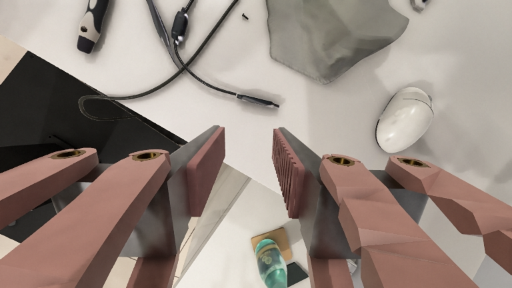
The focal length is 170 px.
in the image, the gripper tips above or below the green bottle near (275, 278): above
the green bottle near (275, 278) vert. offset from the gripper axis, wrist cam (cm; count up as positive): -34.6
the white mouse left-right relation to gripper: right
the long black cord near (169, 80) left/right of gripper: left
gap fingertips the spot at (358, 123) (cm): 22.8
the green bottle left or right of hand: right
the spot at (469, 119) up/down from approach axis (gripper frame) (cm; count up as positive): -1.7
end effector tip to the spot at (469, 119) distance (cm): 42.5
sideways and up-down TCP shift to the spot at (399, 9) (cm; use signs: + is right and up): (22.8, 14.8)
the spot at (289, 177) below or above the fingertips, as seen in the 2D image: below
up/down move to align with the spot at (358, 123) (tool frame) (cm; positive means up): -1.7
